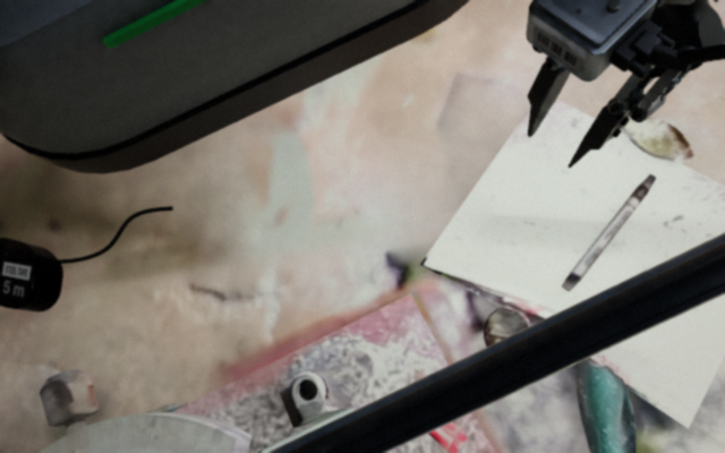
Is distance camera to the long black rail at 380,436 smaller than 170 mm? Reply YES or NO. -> NO.
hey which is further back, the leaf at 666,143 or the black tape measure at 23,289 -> It's the black tape measure.
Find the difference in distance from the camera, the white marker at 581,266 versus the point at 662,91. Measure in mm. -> It's 201 mm deeper.
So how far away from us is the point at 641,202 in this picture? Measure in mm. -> Around 521 mm.
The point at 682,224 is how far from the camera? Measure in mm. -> The camera is 509 mm from the point at 682,224.
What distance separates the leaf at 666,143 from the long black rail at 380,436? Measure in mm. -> Roughly 355 mm.
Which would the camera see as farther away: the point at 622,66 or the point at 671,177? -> That's the point at 671,177.
